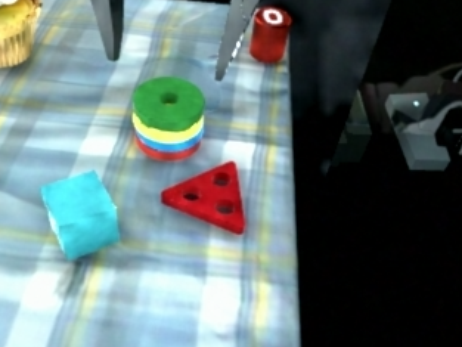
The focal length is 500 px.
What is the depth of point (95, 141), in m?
0.324
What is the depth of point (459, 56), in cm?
182.2
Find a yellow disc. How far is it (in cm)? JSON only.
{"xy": [145, 130], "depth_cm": 30.3}
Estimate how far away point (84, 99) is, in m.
0.347
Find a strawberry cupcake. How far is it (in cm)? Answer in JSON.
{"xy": [9, 15], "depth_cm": 33.0}
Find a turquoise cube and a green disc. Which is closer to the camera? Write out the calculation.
Turquoise cube: pixel (68, 207), depth ≈ 25.2 cm
Green disc: pixel (148, 107), depth ≈ 30.0 cm
Compare the depths: 25.2 < 30.0
Answer: turquoise cube
